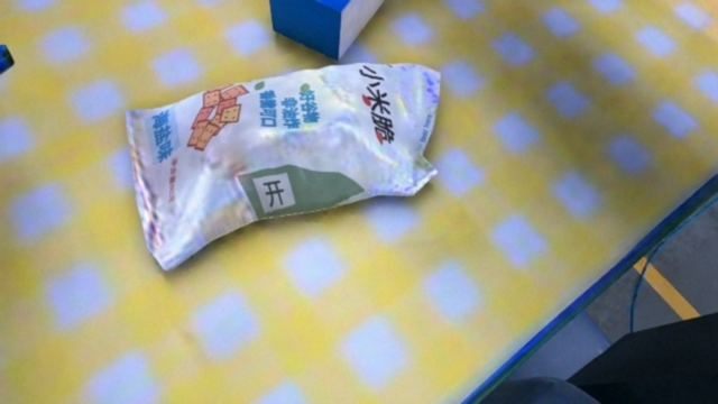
the white snack bag maximum length:
0.176 m
width of the white snack bag in scene:
0.079 m
measured depth of the white snack bag:
0.220 m
